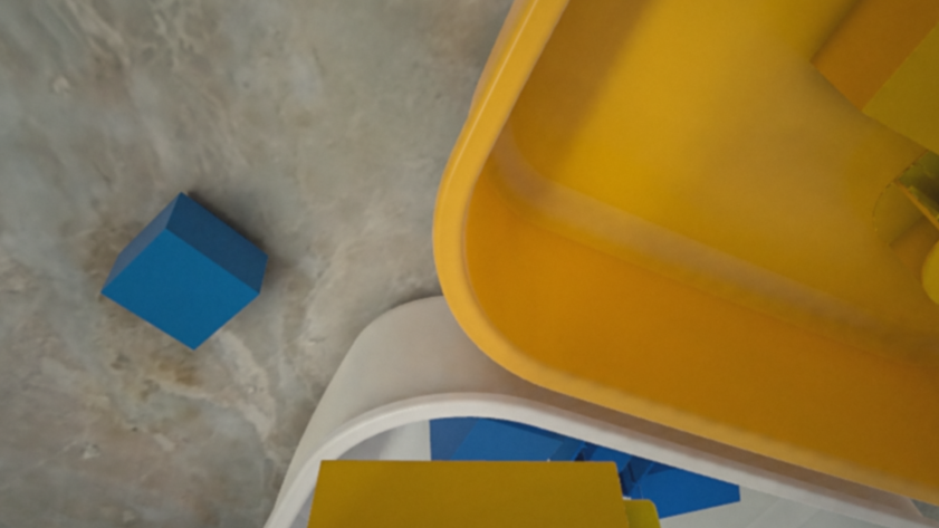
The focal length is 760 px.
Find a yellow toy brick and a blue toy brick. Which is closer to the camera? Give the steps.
Yellow toy brick: pixel (911, 20), depth ≈ 17.8 cm
Blue toy brick: pixel (189, 270), depth ≈ 21.5 cm
Depths: 17.8 < 21.5
Answer: yellow toy brick
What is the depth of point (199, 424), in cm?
29.2
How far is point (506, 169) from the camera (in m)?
0.22
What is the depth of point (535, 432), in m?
0.25
